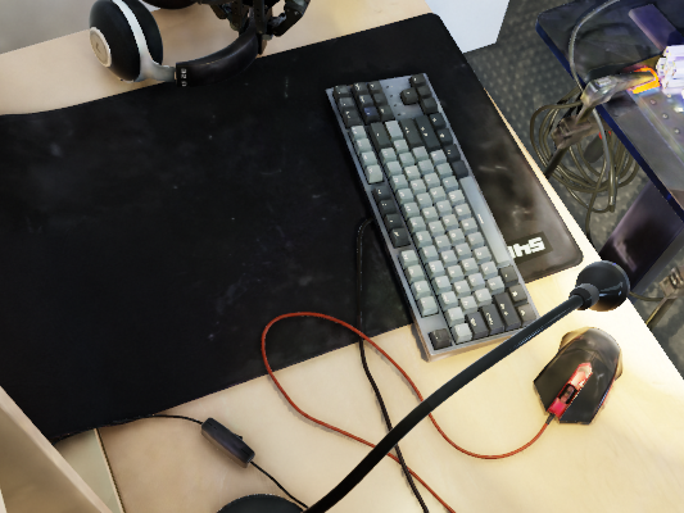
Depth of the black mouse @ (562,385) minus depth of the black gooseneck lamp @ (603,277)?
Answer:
About 34.6 centimeters.
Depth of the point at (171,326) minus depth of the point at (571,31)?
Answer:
About -28.4 centimeters.
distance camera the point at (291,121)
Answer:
About 102.1 centimeters.
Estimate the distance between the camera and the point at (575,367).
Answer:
About 85.7 centimeters.
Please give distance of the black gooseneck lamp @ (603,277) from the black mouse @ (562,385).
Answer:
About 37.2 centimeters.
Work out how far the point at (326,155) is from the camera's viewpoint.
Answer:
About 100.0 centimeters.
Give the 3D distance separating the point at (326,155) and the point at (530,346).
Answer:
About 32.3 centimeters.
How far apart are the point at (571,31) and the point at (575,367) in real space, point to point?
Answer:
About 52.9 centimeters.
